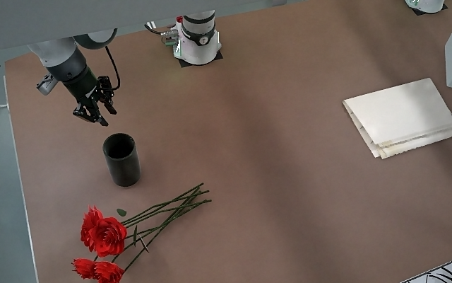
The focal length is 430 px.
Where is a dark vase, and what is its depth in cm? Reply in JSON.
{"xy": [118, 144], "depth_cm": 125.9}
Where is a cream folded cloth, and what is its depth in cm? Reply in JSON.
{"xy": [397, 122], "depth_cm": 149.8}
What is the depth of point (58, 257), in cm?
118.9
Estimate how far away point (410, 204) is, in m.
1.361
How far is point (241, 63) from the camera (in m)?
1.619
